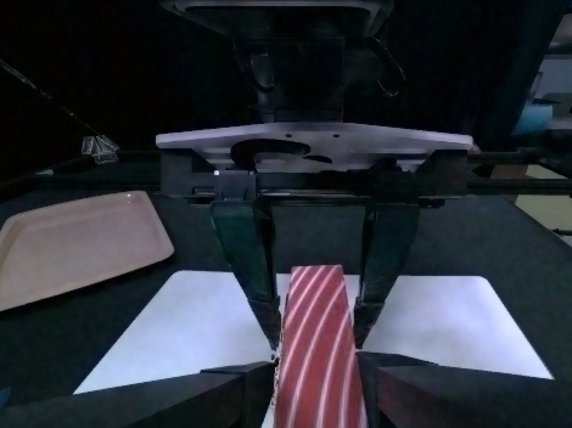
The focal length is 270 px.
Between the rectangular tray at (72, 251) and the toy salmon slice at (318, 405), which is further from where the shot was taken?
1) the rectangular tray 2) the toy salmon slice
1)
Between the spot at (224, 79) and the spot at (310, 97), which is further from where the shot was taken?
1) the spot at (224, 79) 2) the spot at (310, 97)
1)
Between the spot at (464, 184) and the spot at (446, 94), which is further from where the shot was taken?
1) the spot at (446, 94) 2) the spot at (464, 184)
1)
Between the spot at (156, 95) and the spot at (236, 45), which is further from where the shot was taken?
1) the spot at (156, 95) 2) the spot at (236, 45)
1)
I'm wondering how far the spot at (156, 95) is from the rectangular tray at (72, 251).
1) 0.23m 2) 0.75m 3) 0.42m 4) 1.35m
3)
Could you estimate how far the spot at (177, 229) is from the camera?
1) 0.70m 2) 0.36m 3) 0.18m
2)
